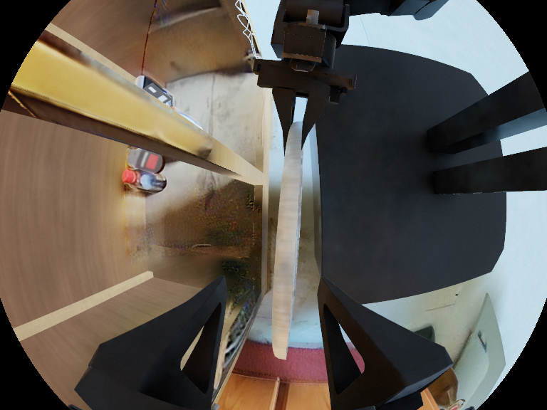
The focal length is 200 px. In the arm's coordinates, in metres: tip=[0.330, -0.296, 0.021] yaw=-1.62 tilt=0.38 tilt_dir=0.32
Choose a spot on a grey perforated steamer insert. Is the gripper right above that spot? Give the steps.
Grey perforated steamer insert: pixel (288, 258)
Going straight down, the gripper lands at: (275, 276)
Error right in the image ≈ 0.007 m
Error up in the image ≈ 0.011 m
Image right, in the arm's axes = (cos(yaw), sin(yaw)) = (cos(-1.62), sin(-1.62)) = (-0.049, -0.999)
Image up, in the arm's axes = (-sin(yaw), cos(yaw)) = (0.999, -0.049)
Move = error right × image right + error up × image up = 0.007 × (-0.049, -0.999) + 0.011 × (0.999, -0.049) = (0.011, -0.008) m
Goal = tip + move = (0.330, -0.296) + (0.011, -0.008) = (0.341, -0.304) m
Length of the move = √(0.011² + (-0.008)²) = 0.014 m
Lined up (within 0.02 m)? 0.014 < 0.02, so yes
